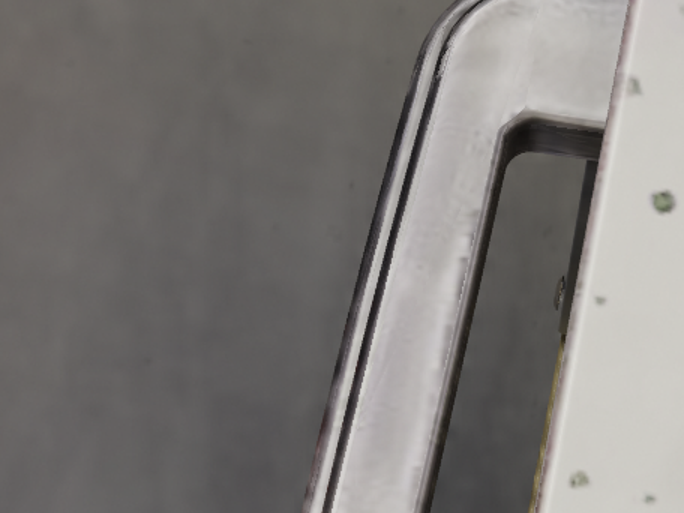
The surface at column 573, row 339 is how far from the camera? 33.0 cm
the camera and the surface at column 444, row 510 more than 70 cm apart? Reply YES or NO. YES
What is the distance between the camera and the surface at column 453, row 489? 89.8 cm
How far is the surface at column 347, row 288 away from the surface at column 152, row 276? 5.7 cm
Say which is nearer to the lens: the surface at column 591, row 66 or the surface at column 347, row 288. the surface at column 591, row 66
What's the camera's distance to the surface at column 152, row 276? 91.5 cm
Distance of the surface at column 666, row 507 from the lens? 32.6 cm
